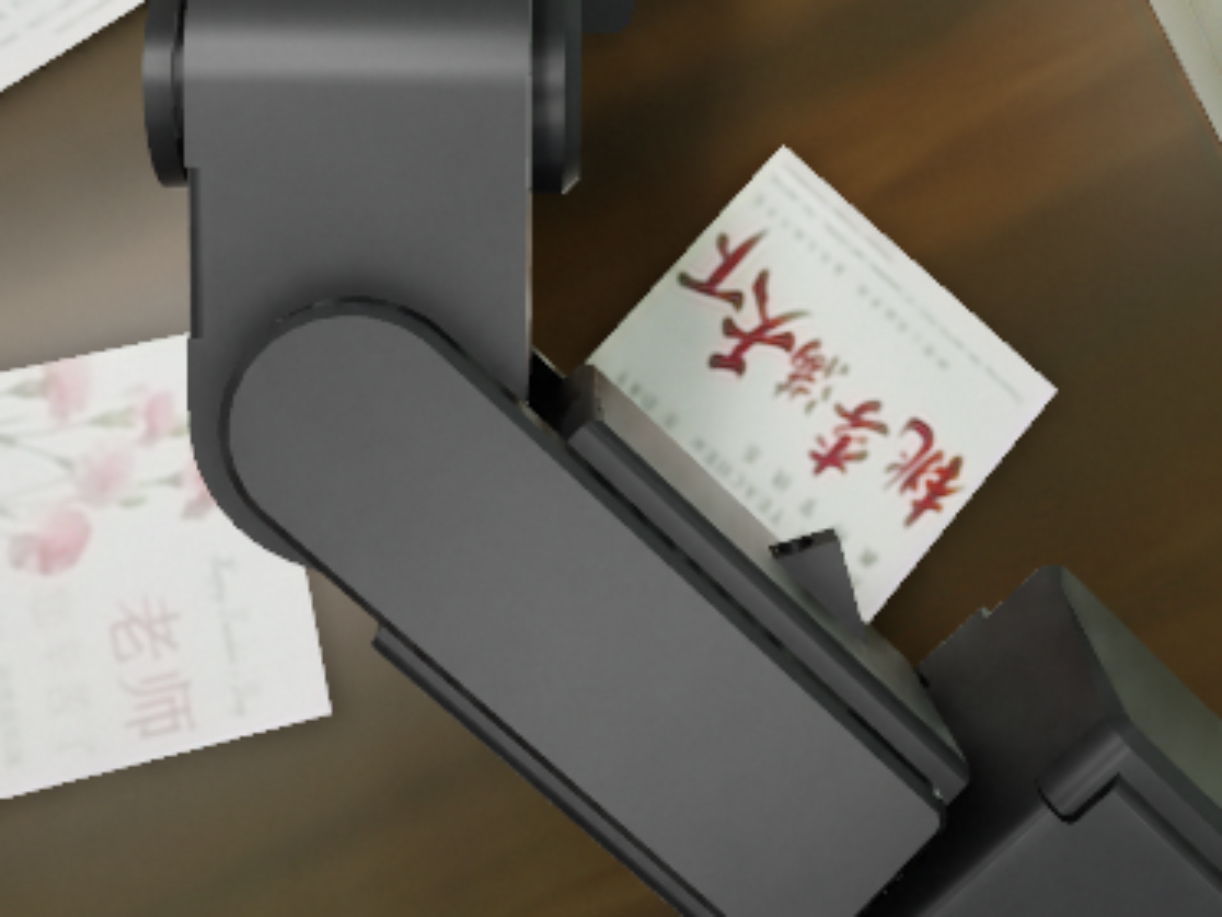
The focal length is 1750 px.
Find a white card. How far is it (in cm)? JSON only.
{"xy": [70, 534], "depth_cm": 47.2}
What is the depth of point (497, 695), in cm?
30.3
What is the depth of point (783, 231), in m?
0.520
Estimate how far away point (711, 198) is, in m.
0.520
